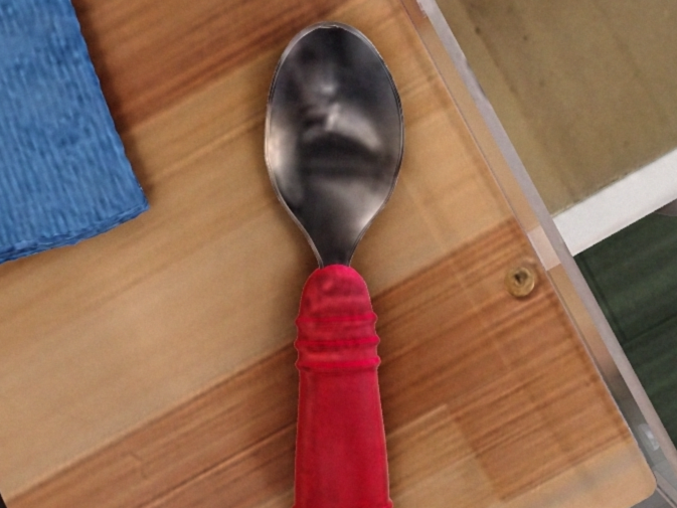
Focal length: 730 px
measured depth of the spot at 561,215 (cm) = 24.5
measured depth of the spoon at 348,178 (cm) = 16.4
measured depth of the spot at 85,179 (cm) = 16.0
